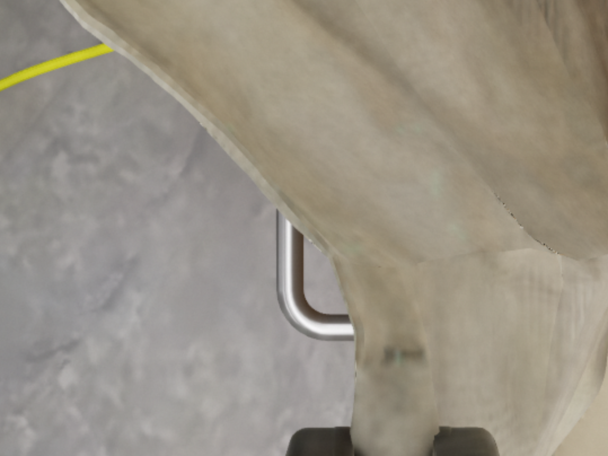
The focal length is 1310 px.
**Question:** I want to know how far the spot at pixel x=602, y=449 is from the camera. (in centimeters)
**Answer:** 43.5

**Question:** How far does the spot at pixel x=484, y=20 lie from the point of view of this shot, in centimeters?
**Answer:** 25.6

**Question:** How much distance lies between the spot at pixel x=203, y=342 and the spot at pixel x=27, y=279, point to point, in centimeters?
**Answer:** 16.0

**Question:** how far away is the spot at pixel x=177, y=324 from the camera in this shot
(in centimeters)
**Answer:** 114.7

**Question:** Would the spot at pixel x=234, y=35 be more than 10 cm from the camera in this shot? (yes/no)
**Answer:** yes

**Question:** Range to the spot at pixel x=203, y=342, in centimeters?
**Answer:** 114.8

